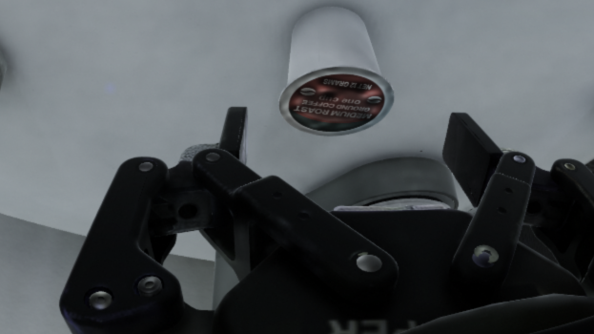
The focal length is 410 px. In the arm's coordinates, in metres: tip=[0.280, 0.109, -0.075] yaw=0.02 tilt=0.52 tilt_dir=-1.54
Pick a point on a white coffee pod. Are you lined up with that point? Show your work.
White coffee pod: at (337, 42)
Spot straight below the gripper: (345, 104)
Gap right in the image ≈ -0.005 m
Gap up in the image ≈ 0.019 m
Image right, in the arm's axes = (cos(yaw), sin(yaw)) = (cos(0.02), sin(0.02)) = (1.000, 0.020)
Image up, in the arm's axes = (-sin(yaw), cos(yaw)) = (-0.020, 1.000)
Move = gap right × image right + gap up × image up = -0.005 × (1.000, 0.020) + 0.019 × (-0.020, 1.000) = (-0.005, 0.019) m
New position = tip + move = (0.280, 0.109) + (-0.005, 0.019) = (0.275, 0.128) m
Distance to move = √((-0.005)² + 0.019²) = 0.01965 m
Lined up (within 0.02 m)? 0.01965 < 0.02, so yes
